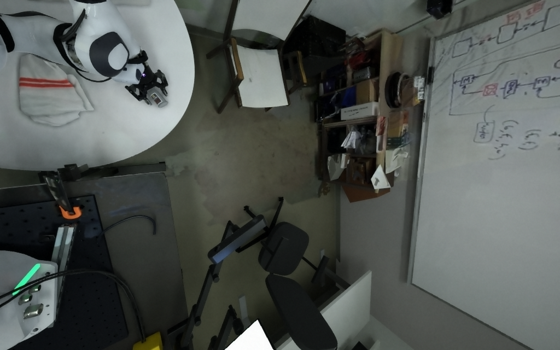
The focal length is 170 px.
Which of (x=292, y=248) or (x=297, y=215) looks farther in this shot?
(x=297, y=215)

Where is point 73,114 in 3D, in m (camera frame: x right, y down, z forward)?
(-0.715, -0.211, 0.590)

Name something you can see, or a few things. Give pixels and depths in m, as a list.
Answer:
- red striped towel (65,101): 0.570 m
- pepper shaker (158,99): 0.696 m

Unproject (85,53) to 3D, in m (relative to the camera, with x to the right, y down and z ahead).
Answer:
(-0.447, -0.280, 0.393)

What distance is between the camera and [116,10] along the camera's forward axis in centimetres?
42.4

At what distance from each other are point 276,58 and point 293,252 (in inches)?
67.93

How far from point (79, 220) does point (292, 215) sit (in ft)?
6.426

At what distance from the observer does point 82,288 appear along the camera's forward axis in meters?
0.455

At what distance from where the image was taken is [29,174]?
101.8cm

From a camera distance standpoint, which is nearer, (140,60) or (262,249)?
(140,60)

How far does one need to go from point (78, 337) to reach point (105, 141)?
0.616 m

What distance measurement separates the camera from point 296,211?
2.252 metres

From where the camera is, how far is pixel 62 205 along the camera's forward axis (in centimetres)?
39.7

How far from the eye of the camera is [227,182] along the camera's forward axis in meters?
1.685

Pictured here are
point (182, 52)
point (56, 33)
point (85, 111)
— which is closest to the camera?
point (56, 33)

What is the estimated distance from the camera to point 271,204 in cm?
201.3

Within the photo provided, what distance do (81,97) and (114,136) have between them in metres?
0.147

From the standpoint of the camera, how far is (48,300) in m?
0.394
